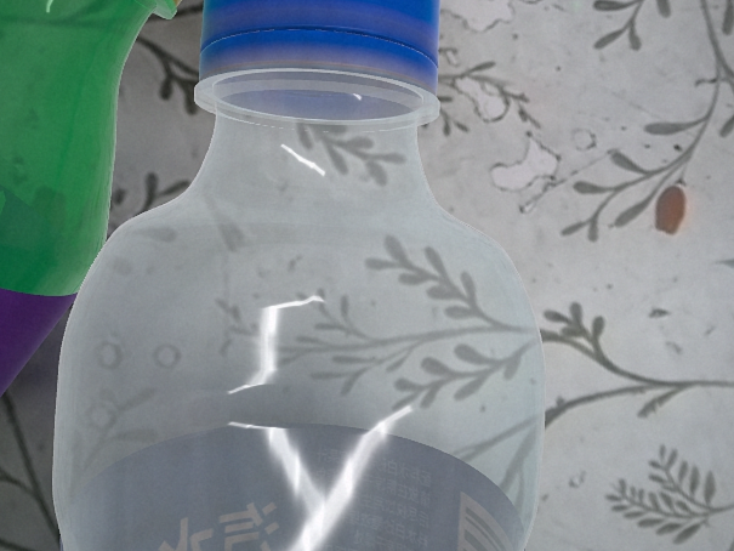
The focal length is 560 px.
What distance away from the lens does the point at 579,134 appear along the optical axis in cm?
12.3

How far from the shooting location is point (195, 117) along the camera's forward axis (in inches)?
4.40

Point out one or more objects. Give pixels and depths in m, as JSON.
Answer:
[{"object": "clear plastic bottle", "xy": [336, 448], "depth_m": 0.045}]

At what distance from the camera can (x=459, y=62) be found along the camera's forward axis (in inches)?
4.66

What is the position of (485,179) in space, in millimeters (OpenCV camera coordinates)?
(25, -21, 121)

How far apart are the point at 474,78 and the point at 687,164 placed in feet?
0.17

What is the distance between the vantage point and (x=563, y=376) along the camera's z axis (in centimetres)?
12.7

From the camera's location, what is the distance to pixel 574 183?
124 millimetres

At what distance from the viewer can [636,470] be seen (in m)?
0.13

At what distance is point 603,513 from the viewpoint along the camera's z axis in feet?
0.43

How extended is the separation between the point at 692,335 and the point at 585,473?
39 millimetres

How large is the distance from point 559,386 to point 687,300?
0.114ft

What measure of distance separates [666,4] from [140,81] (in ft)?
0.38

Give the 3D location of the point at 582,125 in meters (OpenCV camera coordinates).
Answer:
(0.047, -0.033, 0.123)

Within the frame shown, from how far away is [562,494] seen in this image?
129 millimetres

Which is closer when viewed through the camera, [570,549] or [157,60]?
[157,60]
